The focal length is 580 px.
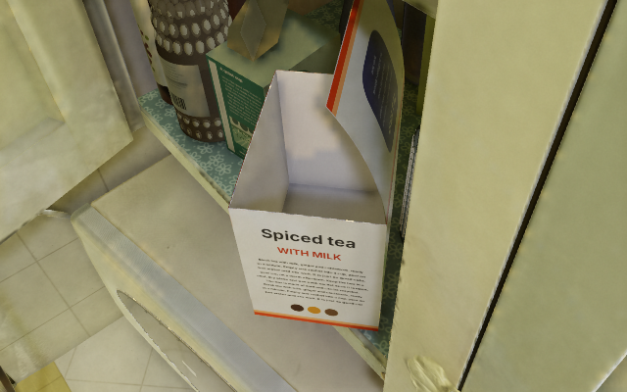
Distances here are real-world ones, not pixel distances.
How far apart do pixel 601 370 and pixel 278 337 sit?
0.377 meters

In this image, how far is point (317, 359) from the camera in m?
0.522

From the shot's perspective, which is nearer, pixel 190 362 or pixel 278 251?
pixel 278 251

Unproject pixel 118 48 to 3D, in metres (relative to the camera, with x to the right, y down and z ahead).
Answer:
(-0.182, -0.137, 0.542)

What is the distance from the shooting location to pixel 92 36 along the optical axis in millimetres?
504

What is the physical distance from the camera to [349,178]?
50.1cm

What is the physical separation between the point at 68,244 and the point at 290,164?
0.348 metres

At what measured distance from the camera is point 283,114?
45.7cm

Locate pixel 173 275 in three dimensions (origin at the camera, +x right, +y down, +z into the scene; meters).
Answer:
(-0.140, 0.080, 0.583)

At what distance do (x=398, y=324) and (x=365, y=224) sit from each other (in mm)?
61

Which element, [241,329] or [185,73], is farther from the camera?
[241,329]

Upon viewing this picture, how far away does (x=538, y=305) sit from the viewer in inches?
7.77

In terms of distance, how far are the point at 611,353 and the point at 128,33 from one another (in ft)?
1.675

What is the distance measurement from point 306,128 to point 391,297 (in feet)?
0.486

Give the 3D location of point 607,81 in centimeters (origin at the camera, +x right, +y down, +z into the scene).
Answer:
(6.8, -2.6, 13.3)

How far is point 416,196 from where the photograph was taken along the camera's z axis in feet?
0.730

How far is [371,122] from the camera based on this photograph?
0.308m

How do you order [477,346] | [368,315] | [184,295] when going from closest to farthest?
[477,346], [368,315], [184,295]

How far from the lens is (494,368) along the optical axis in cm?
24.4

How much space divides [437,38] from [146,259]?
1.601ft

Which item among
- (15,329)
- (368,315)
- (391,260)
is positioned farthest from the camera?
(15,329)

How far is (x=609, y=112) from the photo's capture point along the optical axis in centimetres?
13.7

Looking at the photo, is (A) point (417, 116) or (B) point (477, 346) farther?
(A) point (417, 116)
